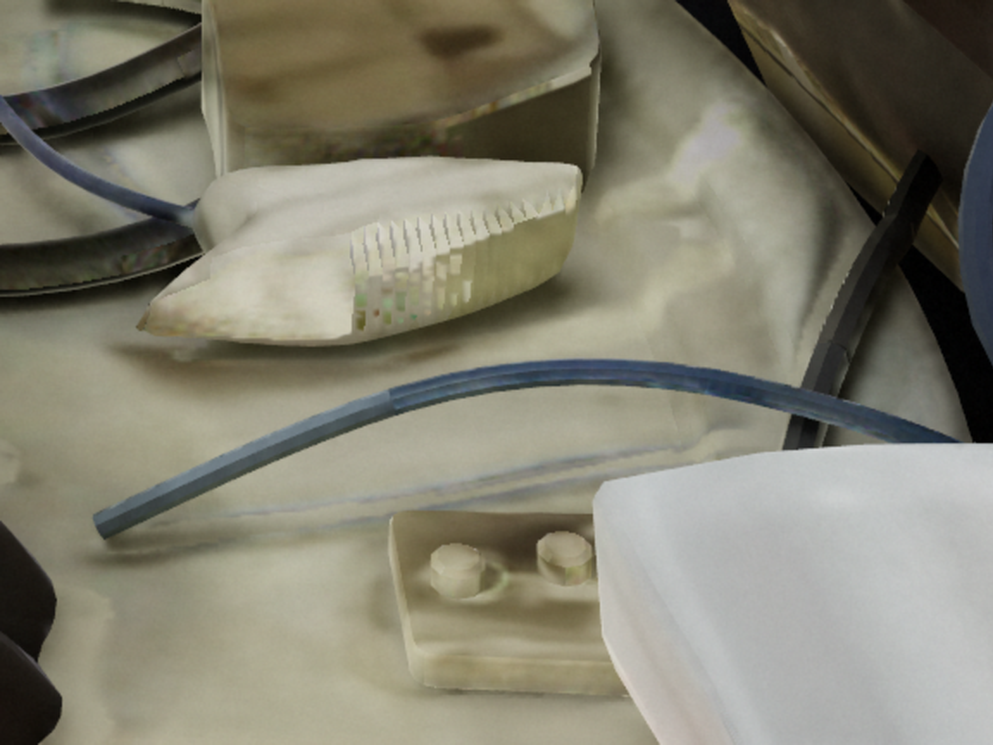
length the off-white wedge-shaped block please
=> 0.051 m
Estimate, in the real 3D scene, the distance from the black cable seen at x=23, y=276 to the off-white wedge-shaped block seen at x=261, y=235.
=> 0.036 m
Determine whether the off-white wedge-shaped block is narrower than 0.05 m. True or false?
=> True
